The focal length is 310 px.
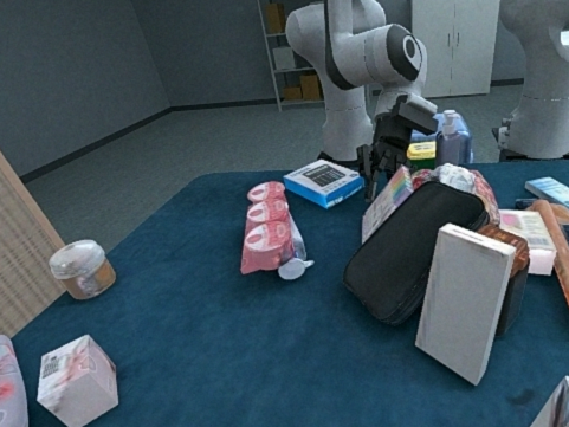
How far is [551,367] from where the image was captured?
0.319m

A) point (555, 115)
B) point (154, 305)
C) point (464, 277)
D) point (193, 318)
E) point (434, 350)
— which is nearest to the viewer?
point (464, 277)

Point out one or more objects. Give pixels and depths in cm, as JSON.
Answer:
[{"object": "white box", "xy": [456, 267], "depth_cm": 32.5}]

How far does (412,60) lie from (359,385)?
51.3 centimetres

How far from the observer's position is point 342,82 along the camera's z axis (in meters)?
0.599

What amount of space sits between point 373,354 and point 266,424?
0.139 m

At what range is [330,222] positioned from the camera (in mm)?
638

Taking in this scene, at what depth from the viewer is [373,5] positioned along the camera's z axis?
685 millimetres

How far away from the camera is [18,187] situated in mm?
1119

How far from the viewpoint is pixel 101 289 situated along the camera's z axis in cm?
61.7

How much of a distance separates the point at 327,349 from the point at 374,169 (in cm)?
32.6

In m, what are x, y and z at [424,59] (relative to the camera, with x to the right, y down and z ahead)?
(0.286, -0.313, 0.575)

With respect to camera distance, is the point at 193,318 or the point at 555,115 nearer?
the point at 193,318

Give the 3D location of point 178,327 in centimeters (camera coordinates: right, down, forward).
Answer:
(-14.5, 16.2, 51.2)

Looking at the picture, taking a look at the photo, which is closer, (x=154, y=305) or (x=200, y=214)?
(x=154, y=305)

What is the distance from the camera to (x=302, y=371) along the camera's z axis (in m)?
0.401

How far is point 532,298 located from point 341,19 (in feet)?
1.870

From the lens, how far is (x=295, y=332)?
449mm
